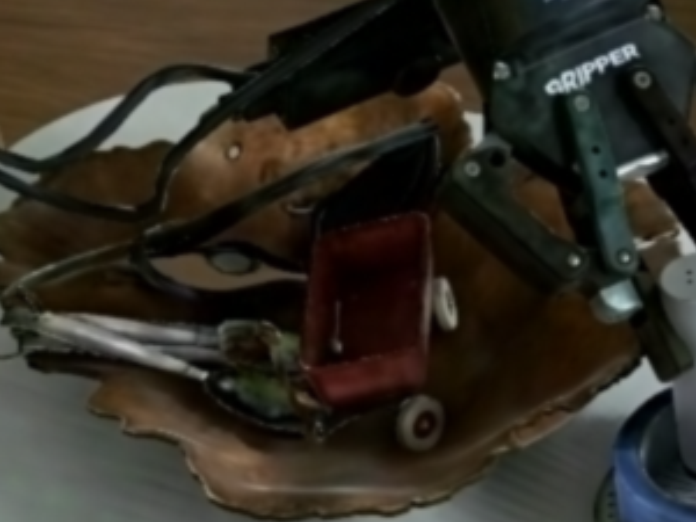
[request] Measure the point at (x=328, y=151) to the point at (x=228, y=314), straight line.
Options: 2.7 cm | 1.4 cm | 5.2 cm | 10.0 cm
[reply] 10.0 cm
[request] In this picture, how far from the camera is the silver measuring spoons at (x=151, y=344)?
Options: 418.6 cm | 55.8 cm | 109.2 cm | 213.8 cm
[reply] 109.2 cm
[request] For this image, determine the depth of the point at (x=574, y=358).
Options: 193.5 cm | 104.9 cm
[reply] 104.9 cm
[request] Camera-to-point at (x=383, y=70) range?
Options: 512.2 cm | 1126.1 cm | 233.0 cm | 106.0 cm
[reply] 106.0 cm
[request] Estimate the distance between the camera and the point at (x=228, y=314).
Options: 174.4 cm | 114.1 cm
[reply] 114.1 cm
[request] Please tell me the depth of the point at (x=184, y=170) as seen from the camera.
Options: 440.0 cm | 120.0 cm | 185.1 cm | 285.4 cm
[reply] 120.0 cm
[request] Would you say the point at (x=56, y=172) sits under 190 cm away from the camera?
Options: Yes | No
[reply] Yes
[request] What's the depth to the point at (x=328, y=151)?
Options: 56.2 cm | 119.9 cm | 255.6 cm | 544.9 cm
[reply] 119.9 cm
